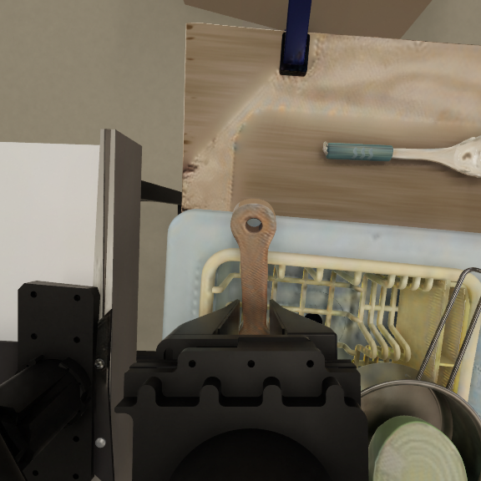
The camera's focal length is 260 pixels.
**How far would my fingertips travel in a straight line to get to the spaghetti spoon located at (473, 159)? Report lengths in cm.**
roughly 24.5 cm

